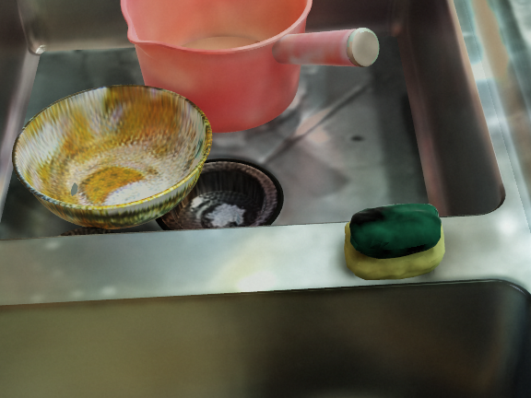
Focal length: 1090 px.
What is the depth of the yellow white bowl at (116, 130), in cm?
94.5
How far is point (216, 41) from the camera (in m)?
1.146
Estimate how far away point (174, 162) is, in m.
1.015
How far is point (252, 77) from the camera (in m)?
1.005
